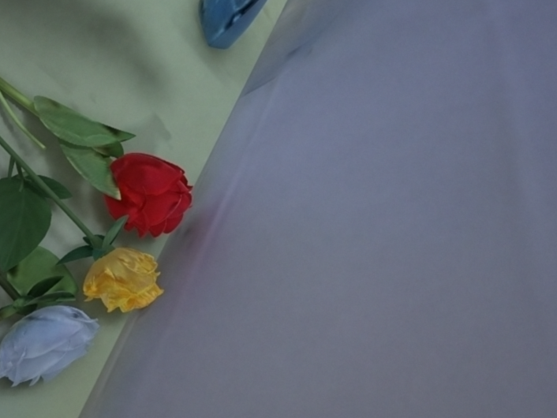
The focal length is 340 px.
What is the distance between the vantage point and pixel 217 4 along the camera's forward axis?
1.384 feet

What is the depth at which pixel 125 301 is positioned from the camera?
0.700 ft

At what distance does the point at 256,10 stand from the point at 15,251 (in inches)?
14.28

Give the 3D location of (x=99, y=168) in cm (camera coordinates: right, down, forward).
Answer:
(-12.6, -2.7, 23.9)

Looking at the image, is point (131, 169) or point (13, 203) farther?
point (131, 169)

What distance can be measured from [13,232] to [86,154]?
7.0cm

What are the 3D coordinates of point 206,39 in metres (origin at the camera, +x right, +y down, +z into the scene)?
(-0.091, -0.206, 0.440)

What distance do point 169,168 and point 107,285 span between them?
0.103 meters

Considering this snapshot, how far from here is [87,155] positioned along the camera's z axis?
240 mm

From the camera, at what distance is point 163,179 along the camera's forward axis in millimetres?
256

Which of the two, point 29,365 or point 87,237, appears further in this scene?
point 87,237

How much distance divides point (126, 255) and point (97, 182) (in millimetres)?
55

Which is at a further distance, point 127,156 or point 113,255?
point 127,156

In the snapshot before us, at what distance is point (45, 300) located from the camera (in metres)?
0.183

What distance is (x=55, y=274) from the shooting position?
220 millimetres

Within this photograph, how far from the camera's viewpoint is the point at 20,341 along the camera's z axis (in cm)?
17.1

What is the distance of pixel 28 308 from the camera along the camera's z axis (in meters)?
0.188
